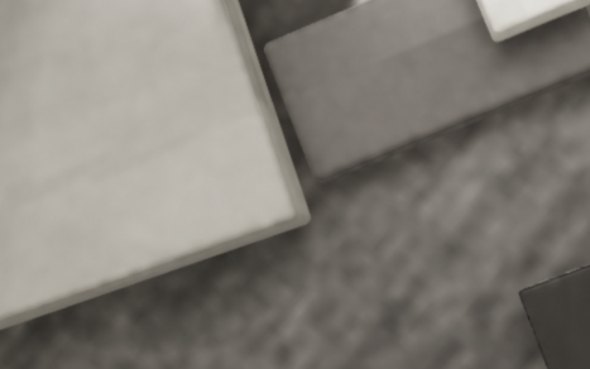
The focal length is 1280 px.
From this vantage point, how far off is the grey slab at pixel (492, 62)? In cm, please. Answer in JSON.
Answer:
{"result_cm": 62.4}
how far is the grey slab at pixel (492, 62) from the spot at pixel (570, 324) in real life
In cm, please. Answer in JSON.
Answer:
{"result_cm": 13.1}
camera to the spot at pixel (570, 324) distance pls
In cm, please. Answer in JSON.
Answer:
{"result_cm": 60.5}
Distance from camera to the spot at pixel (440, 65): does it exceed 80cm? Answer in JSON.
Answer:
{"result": false}
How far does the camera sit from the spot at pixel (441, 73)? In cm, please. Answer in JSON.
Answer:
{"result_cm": 62.8}
